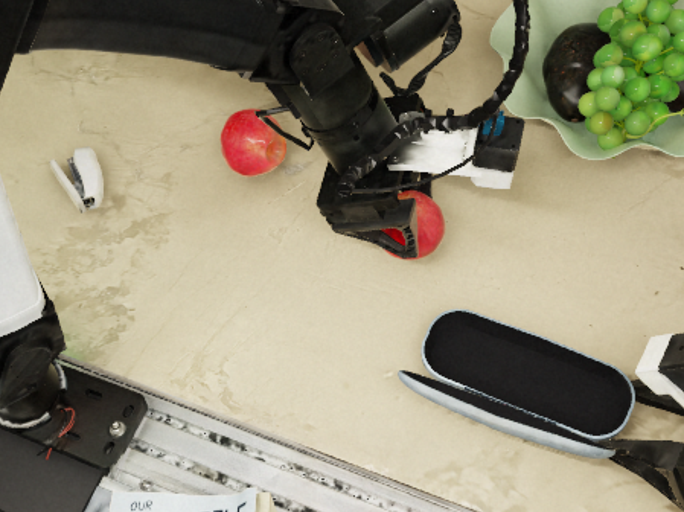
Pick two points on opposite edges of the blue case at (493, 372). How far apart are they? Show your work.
Actual size: about 16.3 cm
Endpoints: (422, 343), (625, 426)
Size in the image = sqrt((625 - 422)^2 + (426 - 343)^2) = 219 px
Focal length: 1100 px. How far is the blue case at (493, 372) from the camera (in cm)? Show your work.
Depth = focal length * actual size / size in the image = 1100 * 16.3 / 219 = 81.9 cm
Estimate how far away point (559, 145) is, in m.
0.957
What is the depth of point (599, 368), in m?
0.838
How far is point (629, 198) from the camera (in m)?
0.922
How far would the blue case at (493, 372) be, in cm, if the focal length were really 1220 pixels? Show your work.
Depth = focal length * actual size / size in the image = 1220 * 16.3 / 219 = 90.8 cm
